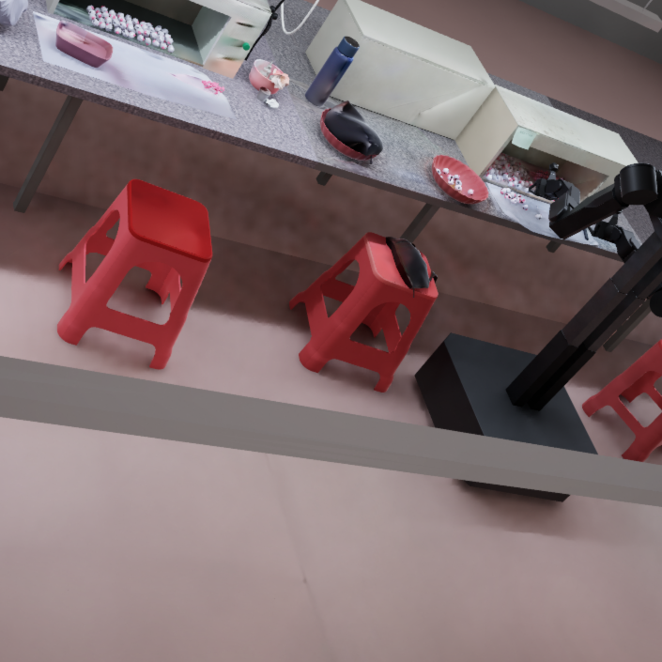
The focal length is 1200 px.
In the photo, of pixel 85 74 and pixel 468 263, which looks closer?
pixel 85 74

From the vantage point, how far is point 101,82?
3.72 metres

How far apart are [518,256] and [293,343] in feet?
6.46

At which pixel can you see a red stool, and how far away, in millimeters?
(181, 238), 3807 millimeters

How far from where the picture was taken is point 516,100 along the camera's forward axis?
186.52 inches

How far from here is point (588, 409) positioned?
5369 millimetres

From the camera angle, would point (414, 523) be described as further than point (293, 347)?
No

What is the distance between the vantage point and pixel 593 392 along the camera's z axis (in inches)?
218.89

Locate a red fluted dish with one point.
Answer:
(450, 162)

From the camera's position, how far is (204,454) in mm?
3871

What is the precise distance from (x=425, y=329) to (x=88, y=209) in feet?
5.08

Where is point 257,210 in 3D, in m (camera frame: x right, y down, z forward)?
(-0.312, -0.511, 5.086)

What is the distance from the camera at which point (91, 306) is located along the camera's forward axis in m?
3.83

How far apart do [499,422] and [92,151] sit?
1.91 m

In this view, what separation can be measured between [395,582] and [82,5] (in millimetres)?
2175

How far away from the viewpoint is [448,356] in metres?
4.63

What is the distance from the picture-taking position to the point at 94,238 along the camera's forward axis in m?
4.10

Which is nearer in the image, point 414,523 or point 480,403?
point 414,523

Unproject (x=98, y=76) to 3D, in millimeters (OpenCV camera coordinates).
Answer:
(-725, -792, 3725)
